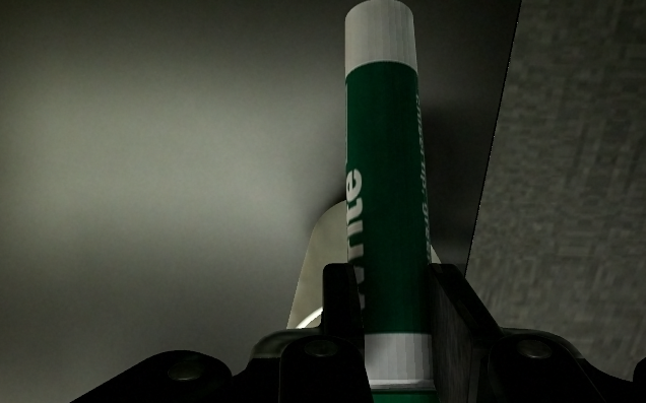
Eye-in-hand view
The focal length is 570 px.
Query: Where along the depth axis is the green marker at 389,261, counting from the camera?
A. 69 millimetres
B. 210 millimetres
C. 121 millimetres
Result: C. 121 millimetres
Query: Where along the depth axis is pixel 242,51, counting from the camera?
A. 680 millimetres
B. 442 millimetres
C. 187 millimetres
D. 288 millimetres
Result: D. 288 millimetres
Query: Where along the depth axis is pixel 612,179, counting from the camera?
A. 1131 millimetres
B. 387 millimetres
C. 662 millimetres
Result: A. 1131 millimetres
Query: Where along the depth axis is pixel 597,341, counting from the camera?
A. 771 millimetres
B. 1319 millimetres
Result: B. 1319 millimetres
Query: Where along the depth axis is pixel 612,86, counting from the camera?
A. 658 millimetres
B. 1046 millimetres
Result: B. 1046 millimetres
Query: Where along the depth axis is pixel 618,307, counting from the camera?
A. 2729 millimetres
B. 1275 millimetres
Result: B. 1275 millimetres
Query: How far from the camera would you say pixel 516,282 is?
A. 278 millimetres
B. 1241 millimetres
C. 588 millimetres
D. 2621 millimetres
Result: B. 1241 millimetres
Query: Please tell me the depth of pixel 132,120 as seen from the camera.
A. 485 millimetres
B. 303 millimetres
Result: B. 303 millimetres
